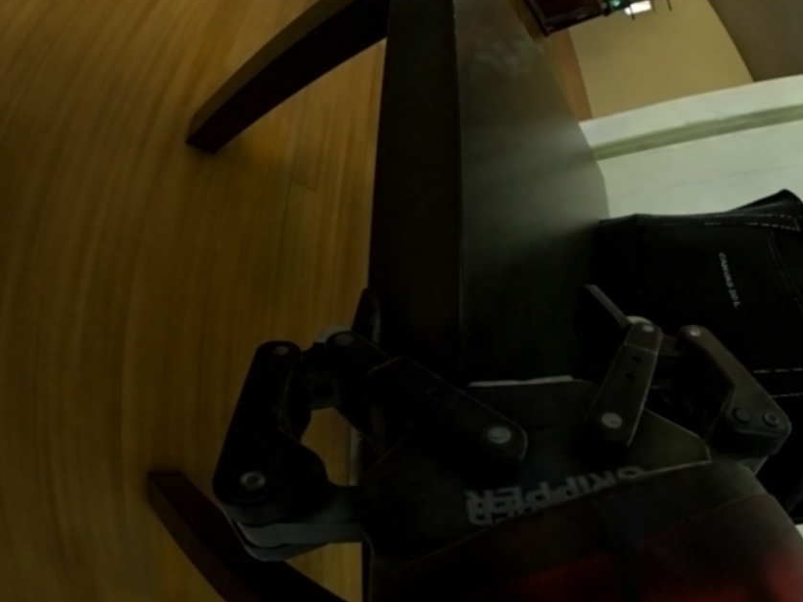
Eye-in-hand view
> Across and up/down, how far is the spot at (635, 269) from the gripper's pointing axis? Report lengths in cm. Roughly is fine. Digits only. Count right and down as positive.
21, 6
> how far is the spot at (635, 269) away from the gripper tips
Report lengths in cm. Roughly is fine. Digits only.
27
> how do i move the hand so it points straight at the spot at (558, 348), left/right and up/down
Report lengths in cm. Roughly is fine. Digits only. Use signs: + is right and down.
7, 7
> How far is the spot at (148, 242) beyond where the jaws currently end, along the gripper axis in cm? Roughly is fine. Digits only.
24
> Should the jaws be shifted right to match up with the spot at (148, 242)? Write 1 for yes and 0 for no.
0
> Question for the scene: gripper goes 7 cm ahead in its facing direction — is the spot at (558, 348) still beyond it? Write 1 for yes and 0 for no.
0
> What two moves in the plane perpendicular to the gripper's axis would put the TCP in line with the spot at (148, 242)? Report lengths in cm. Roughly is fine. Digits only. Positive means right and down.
-37, 5
